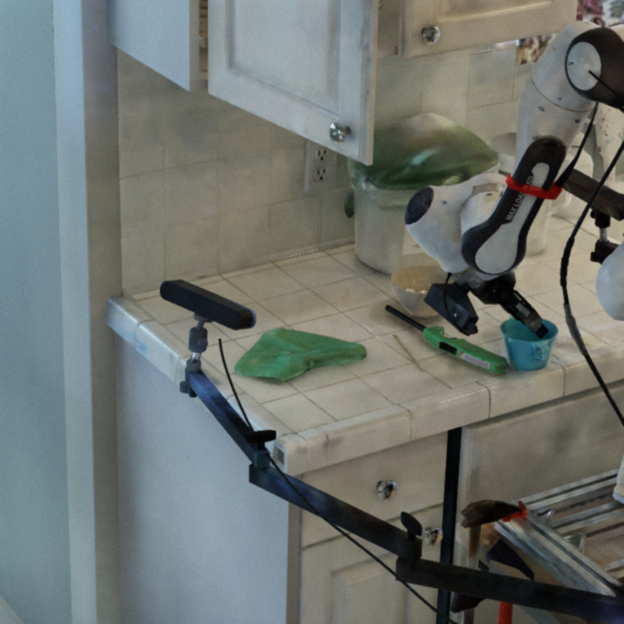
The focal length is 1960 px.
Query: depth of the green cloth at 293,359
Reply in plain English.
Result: 10.8 feet or so.
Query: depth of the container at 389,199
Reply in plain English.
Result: 11.6 feet or so.
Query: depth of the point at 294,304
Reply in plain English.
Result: 11.6 feet or so.
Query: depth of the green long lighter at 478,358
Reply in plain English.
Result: 10.9 feet or so.
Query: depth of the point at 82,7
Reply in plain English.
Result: 10.8 feet or so.
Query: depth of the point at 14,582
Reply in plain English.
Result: 13.8 feet or so.
